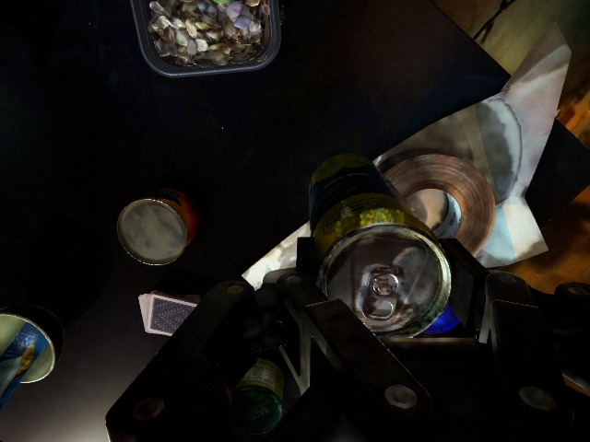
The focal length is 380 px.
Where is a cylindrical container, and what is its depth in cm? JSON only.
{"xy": [185, 203], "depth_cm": 47.4}
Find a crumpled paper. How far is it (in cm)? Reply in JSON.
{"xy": [477, 132], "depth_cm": 44.9}
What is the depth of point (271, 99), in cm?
45.5
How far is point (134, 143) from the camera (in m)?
0.480
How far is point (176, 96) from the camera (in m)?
0.459
